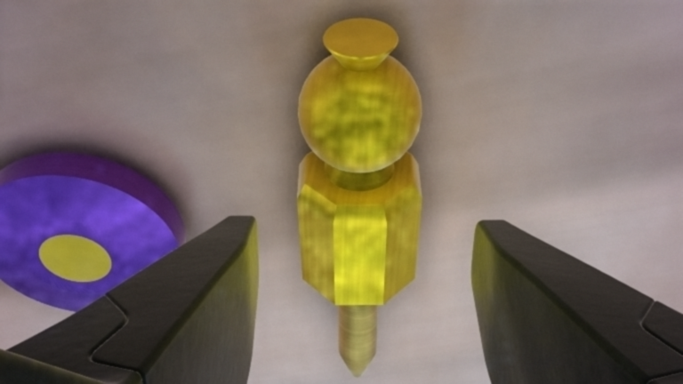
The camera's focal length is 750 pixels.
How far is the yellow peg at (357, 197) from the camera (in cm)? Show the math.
True size ≈ 2.0 cm
Edges: (297, 197), (422, 197)
Size in pixels = 422 - 297 = 125 px
Depth = focal length · true size / size in pixels = 750 · 2.0 / 125 = 12.0 cm
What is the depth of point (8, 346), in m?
0.176
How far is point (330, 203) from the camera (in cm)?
11.8
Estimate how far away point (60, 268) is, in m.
0.141
